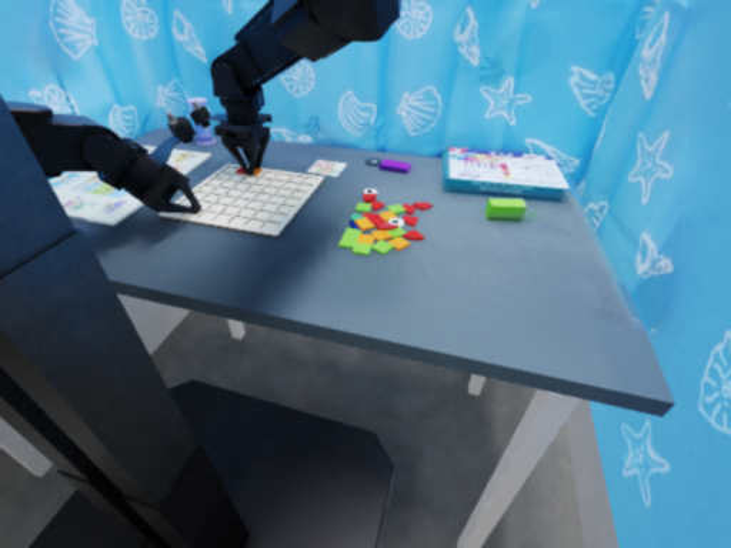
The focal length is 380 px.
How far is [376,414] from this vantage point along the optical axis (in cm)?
116.8

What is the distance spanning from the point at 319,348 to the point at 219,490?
0.811 m

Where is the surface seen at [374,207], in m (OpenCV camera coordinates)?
(0.016, -0.117, 0.666)

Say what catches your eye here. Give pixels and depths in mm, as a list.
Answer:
- green rectangular block (503, 207): 631 mm
- game box (528, 176): 724 mm
- white grid board (270, 216): 637 mm
- pattern card (327, 167): 798 mm

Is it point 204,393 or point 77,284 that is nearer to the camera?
point 77,284

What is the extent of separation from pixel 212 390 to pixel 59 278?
752 mm

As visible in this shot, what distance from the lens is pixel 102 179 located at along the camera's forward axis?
510mm

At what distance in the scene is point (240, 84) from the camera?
0.629 m

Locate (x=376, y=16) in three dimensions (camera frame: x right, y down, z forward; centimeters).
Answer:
(1.2, -28.8, 42.3)

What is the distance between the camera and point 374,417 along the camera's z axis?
1.161 meters

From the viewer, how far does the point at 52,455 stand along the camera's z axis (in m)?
0.421

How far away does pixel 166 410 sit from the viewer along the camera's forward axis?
0.409 m

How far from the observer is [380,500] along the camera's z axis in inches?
29.78

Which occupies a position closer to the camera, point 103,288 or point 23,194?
point 23,194

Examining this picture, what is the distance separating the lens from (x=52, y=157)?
44.3cm

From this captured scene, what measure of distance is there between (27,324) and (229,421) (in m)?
0.705

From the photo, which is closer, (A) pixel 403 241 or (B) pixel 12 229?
(B) pixel 12 229
